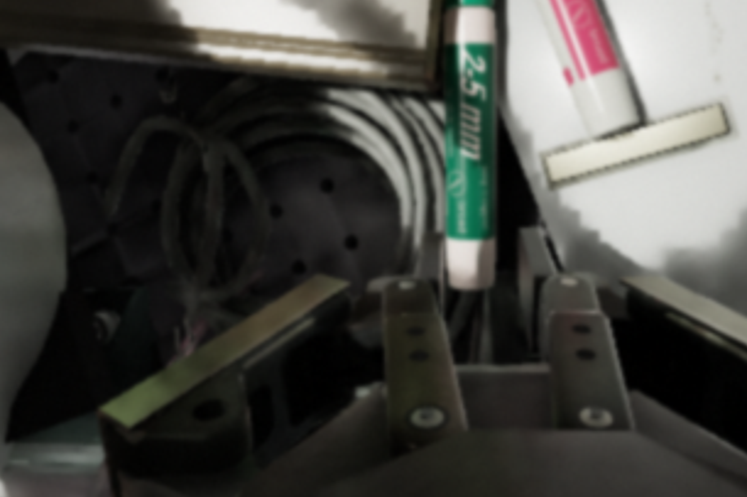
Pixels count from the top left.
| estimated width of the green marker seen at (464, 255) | 1.6 centimetres. |
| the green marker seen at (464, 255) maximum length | 9.4 centimetres. |
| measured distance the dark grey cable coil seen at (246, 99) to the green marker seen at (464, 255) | 11.6 centimetres. |
